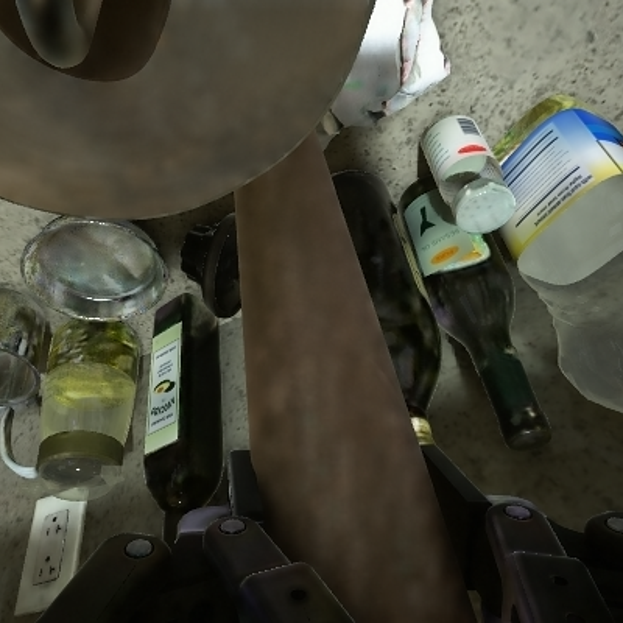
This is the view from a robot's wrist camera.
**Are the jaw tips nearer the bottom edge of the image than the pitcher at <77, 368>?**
Yes

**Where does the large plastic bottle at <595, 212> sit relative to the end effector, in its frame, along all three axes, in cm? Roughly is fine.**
Right by 22 cm, then up by 7 cm, then forward by 21 cm

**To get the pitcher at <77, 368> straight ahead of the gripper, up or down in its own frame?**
Down

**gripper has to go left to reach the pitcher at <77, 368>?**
Yes

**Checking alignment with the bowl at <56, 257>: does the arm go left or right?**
Left

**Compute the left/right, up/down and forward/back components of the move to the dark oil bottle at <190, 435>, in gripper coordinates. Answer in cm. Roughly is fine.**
Left by 5 cm, then down by 11 cm, then forward by 32 cm

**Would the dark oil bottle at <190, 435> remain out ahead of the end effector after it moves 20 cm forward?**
Yes

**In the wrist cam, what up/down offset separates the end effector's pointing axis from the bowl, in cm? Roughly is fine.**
Up by 3 cm

